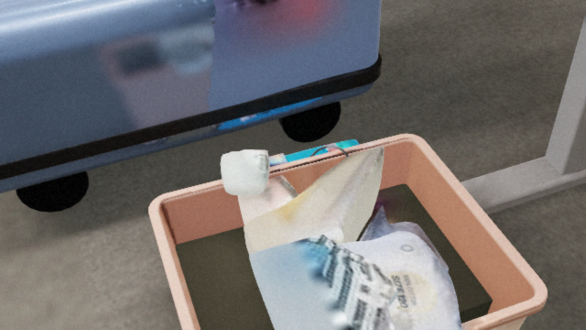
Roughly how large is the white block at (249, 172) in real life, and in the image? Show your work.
Actual span ≈ 6.7 cm
Edges: (221, 172), (268, 172)
Span in the image = 268 − 221 = 47 px
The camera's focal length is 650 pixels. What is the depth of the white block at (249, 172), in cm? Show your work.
Depth = focal length × actual span ÷ span in the image = 650 × 6.7 ÷ 47 = 92.7 cm
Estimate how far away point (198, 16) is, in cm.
94.6
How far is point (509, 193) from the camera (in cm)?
110.5
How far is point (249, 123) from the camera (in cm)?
110.4
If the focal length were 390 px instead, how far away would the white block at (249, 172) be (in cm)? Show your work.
Depth = focal length × actual span ÷ span in the image = 390 × 6.7 ÷ 47 = 55.6 cm
